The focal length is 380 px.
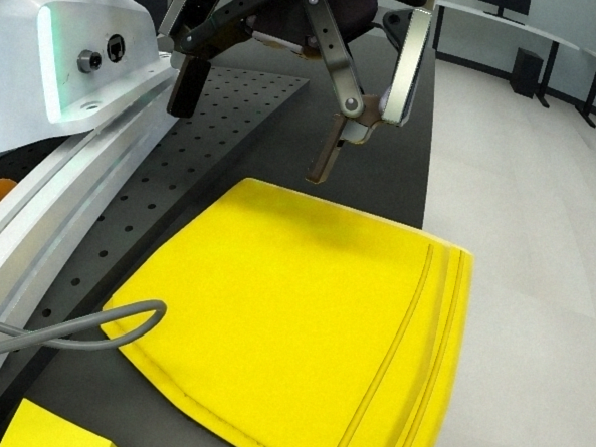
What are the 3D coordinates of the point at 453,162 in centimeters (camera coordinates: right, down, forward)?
(85.4, -33.5, 191.9)

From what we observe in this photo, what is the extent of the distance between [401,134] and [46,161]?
0.337 meters

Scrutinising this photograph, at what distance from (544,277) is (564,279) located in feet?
0.373

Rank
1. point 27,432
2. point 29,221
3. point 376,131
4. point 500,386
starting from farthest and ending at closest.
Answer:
1. point 500,386
2. point 376,131
3. point 29,221
4. point 27,432

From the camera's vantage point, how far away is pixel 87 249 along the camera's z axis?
200 millimetres

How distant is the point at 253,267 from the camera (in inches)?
8.24

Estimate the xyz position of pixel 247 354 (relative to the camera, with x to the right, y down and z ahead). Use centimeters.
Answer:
(-2.3, 6.0, 16.5)

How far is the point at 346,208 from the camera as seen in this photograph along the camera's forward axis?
0.861 ft

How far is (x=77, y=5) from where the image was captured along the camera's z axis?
0.624 ft

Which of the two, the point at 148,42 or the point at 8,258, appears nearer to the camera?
the point at 8,258

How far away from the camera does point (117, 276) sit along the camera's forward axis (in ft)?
0.650

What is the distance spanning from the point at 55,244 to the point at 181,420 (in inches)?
4.69

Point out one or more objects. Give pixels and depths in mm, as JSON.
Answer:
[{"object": "yellow cloth", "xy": [266, 270], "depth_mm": 208}]

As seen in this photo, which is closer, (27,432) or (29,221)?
(27,432)

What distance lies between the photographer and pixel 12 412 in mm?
126

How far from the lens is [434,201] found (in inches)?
62.96

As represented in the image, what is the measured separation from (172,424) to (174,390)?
0.052ft

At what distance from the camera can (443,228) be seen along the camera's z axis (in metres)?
1.452
